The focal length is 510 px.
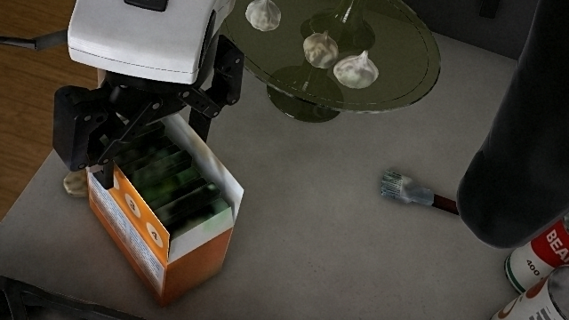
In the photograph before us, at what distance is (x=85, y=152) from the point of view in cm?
35.2

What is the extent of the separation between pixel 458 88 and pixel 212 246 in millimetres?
551

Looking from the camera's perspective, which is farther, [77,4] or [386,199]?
[386,199]

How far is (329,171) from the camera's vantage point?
65.7cm

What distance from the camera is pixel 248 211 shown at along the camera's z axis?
0.589m

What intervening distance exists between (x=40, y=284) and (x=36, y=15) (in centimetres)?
186.1

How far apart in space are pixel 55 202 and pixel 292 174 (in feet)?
0.893

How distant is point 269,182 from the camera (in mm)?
622

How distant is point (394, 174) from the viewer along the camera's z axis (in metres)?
0.668

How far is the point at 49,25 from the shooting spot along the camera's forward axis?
6.606ft

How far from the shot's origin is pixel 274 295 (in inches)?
20.85

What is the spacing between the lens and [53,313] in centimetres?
45.8

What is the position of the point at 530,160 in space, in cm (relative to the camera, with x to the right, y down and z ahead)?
(8.4, 0.0, 17.4)

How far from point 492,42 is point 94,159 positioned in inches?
30.80

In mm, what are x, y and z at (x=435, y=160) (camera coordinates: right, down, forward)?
(212, 1, 716)

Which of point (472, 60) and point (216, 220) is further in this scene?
point (472, 60)

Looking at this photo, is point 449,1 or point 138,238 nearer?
point 138,238
